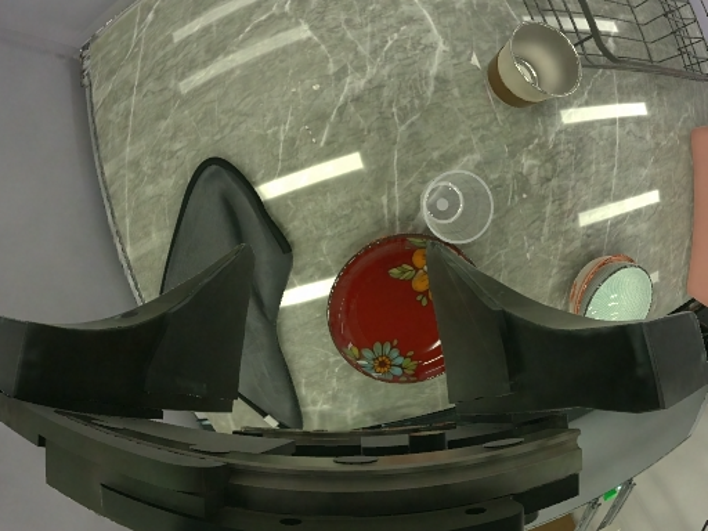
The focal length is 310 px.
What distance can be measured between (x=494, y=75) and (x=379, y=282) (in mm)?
244

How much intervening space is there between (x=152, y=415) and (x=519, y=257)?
35.8 centimetres

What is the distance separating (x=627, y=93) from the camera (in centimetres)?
24.9

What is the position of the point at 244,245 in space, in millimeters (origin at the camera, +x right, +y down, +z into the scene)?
(-51, -9, 135)

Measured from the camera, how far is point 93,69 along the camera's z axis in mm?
280

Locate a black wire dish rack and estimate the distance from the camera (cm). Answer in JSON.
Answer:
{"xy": [624, 62], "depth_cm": 15.4}

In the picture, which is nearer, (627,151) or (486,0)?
(486,0)

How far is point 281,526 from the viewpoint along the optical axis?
0.023 metres

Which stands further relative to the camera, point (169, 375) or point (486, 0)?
point (486, 0)

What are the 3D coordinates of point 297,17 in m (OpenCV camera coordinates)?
(-0.063, -0.281, 0.264)

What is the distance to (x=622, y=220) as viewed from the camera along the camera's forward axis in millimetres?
296

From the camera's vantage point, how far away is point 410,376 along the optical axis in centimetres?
31.2

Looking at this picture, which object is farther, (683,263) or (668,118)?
(683,263)

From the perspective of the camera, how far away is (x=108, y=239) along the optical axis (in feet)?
1.236

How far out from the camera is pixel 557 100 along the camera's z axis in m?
0.268

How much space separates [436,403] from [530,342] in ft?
1.201

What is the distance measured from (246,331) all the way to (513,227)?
33.1 cm

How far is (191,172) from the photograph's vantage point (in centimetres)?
31.8
